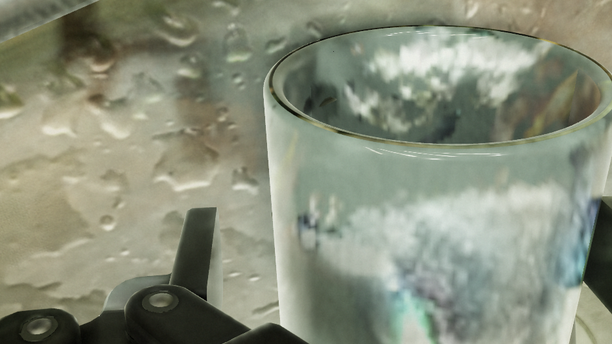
farther item, the spot at (591, 329) vs the spot at (126, 170):
spot at (591, 329)
the spot at (197, 157) camera depth (inches):
7.8
distance from camera to the spot at (76, 26) (inches):
6.8
farther target (the spot at (496, 162), the spot at (3, 278)):
spot at (3, 278)
the spot at (413, 31) z-depth (inches):
7.2
true distance the spot at (3, 278) to the spot at (413, 31) (inches):
5.6
